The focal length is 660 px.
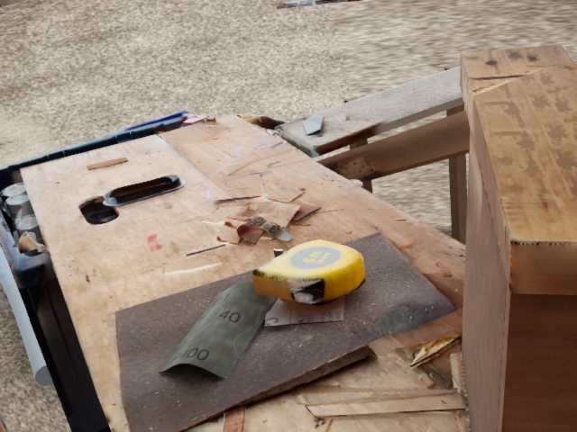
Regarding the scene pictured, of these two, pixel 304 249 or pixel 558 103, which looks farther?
pixel 304 249

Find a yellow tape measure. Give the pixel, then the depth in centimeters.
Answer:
[336, 267], 55.8 centimeters

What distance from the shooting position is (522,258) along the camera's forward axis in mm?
209

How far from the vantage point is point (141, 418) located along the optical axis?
49.8 cm

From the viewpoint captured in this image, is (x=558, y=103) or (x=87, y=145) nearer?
(x=558, y=103)

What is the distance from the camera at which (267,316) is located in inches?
22.68

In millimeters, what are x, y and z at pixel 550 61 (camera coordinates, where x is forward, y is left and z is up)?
(357, -142, 84)

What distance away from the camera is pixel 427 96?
5.183ft

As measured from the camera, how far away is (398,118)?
4.875 feet

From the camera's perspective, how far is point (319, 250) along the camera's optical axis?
59.1cm

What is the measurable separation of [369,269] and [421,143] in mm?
1078

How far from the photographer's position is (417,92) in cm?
162.2

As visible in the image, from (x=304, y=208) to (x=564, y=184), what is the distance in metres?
0.539

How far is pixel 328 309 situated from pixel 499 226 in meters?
0.342

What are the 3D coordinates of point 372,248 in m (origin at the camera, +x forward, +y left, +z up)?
(0.662, -0.085, -0.033)

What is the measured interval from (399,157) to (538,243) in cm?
139.9

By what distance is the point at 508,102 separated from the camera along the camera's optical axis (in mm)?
314

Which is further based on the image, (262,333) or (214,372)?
(262,333)

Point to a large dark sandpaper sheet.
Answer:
(277, 353)
